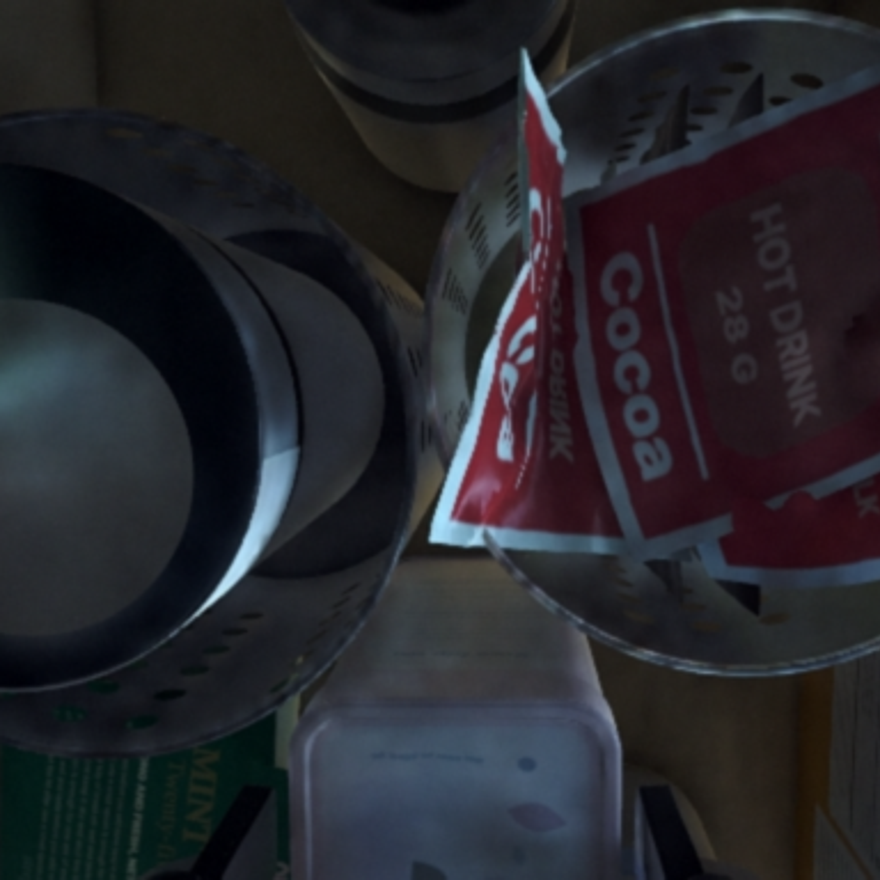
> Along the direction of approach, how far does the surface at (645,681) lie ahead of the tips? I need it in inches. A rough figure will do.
Still 4 in.
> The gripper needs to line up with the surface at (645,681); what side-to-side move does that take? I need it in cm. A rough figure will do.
My estimate is 6 cm right.
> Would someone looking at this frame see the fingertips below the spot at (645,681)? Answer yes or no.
Yes.
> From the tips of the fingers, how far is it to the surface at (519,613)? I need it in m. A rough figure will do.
About 0.05 m from the surface at (519,613).
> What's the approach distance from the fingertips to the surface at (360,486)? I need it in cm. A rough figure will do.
I'd say 9 cm.
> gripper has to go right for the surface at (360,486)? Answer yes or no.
no
